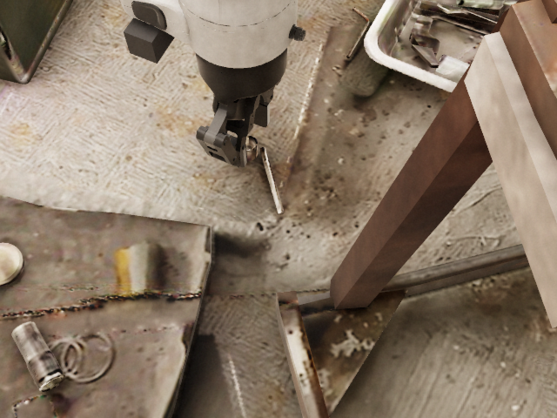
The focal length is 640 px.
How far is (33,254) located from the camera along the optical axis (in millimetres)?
603

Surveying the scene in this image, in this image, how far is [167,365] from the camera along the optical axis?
1.834ft

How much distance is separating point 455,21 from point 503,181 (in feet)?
1.778

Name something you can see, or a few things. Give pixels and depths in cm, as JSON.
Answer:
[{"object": "silver socket", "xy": [40, 367], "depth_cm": 53.4}]

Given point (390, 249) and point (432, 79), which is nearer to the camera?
point (390, 249)

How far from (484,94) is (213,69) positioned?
27.1 centimetres

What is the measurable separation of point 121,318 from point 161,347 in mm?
46

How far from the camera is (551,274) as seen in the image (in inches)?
9.23

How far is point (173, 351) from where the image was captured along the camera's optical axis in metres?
0.564

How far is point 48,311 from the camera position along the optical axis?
579mm

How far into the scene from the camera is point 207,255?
605mm

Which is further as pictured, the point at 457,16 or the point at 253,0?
the point at 457,16

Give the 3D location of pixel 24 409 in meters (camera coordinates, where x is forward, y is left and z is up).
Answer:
(0.541, 0.214, -0.169)

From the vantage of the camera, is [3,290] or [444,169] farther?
[3,290]

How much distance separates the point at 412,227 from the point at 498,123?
15.8 centimetres

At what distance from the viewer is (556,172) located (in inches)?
9.22

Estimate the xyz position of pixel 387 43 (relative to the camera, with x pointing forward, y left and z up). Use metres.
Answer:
(0.721, -0.123, 0.187)

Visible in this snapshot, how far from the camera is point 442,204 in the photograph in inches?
15.10
